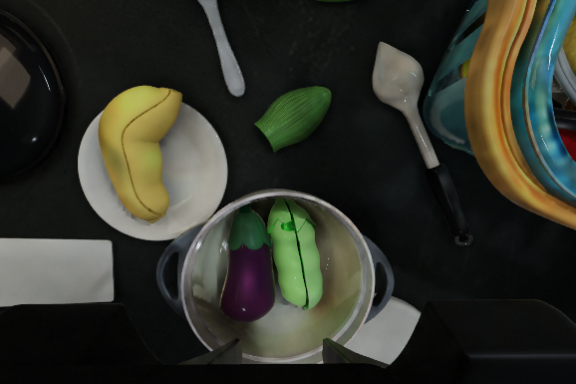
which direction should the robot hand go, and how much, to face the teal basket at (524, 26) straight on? Right 79 millimeters / up 138 millimeters.
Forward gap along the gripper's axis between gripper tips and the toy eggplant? 59 millimeters.
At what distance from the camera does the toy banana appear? 179 millimeters.
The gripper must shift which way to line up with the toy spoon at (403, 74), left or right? Right.
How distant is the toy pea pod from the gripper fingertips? 75 millimeters.
